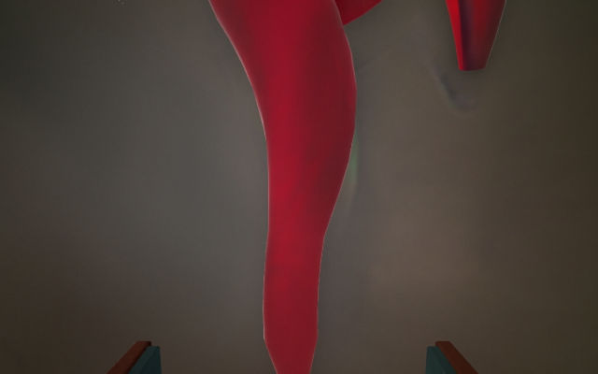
wrist cam: point <287, 346> above or below the jaws' center line, how far
I need it in millimetres. 80 down
i need the depth for point <333, 14>
I need it in millimetres. Number only. 197
how much do we translate the arm in the plane perpendicular to the gripper's axis to target point <306, 211>
I need it in millimetres. 7 right, 22 up
how much sideways and how much vertical for the gripper to target point <333, 14>
I need it in millimetres. 23 right, 150 up
In the direction the gripper is pointing, how far off is point <287, 346> in millimetres? Number only. 113
Measured only along the gripper's pointing direction, how far away from the fingertips is point <306, 211> in millimetres? Number only. 111
